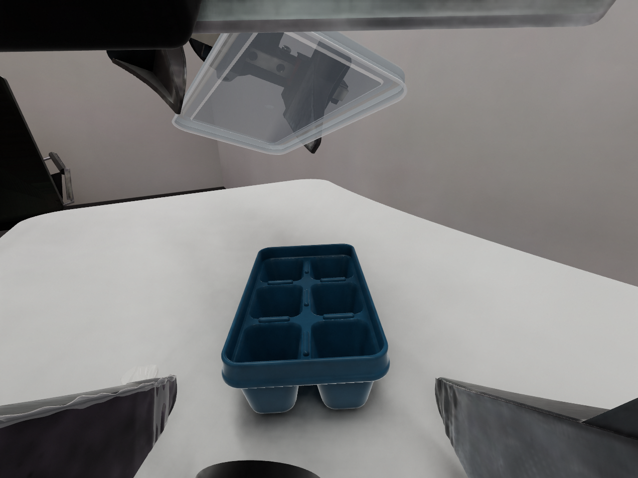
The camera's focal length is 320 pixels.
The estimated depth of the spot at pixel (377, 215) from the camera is 0.385 m.
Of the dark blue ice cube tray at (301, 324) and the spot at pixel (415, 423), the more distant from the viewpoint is the dark blue ice cube tray at (301, 324).
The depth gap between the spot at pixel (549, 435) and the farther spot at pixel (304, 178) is 1.390 m.
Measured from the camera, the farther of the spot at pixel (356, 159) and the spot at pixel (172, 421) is the spot at pixel (356, 159).
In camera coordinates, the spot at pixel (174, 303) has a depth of 0.218 m.
